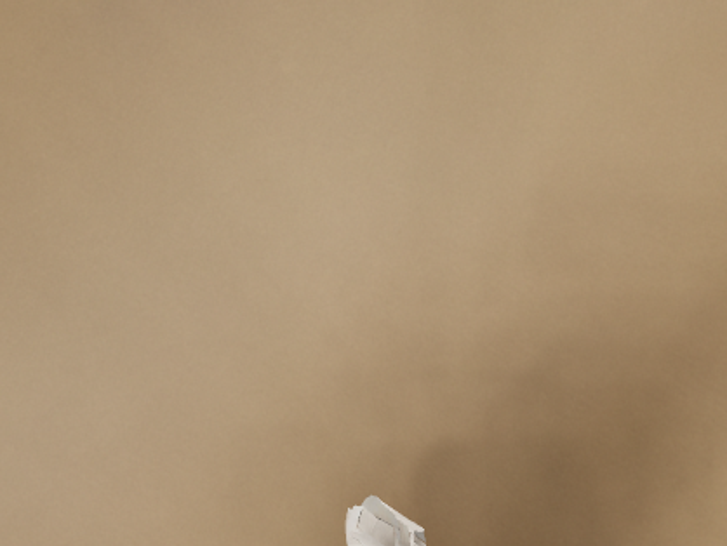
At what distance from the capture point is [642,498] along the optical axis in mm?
201

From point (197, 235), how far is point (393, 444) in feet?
0.256

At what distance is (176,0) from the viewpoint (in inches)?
8.25

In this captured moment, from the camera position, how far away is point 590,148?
0.678ft

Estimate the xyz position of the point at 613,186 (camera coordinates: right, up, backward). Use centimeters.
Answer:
(7.0, 2.4, -20.6)

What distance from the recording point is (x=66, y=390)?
0.203 metres

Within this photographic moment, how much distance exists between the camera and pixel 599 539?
20.0 centimetres

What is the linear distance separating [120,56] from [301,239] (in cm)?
7.1

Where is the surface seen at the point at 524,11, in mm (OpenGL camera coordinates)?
(46, 74, -209)

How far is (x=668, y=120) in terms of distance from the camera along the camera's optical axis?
0.207 m

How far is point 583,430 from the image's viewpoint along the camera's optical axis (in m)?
0.202

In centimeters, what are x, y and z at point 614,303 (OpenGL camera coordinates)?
(7.0, -0.8, -20.4)

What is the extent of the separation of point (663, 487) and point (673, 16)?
13.2 cm

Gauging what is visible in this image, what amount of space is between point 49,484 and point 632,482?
0.157 m

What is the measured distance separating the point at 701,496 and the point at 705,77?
0.385 feet

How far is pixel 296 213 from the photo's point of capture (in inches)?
8.11

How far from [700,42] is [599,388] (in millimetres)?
102

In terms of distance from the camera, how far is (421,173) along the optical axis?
0.677 feet
